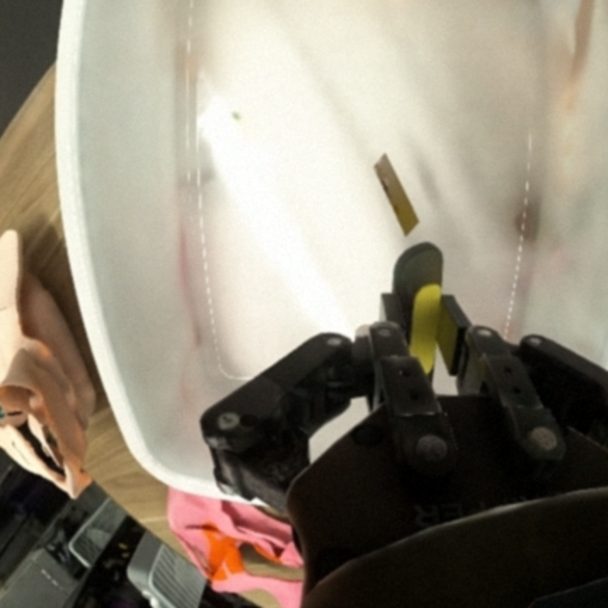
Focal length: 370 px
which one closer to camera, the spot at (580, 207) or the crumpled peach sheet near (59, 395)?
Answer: spot at (580, 207)
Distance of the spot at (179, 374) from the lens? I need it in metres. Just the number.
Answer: 0.23
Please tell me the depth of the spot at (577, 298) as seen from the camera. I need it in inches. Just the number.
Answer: 6
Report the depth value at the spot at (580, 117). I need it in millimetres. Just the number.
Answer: 128
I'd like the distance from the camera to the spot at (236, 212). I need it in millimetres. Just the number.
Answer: 227
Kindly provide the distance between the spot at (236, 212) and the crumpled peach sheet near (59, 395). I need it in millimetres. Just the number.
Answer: 204
